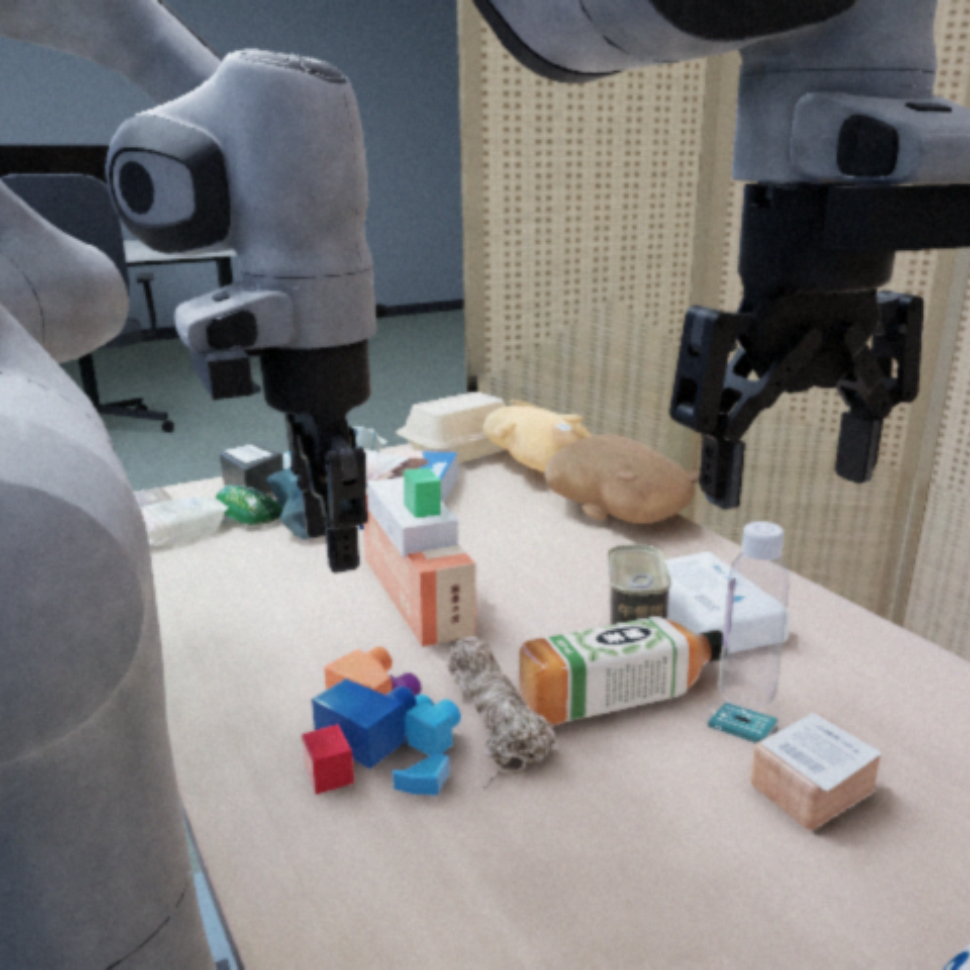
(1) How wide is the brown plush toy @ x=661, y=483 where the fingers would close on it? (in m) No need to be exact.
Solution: 0.12
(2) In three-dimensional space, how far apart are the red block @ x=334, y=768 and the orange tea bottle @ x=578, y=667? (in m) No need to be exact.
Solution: 0.21
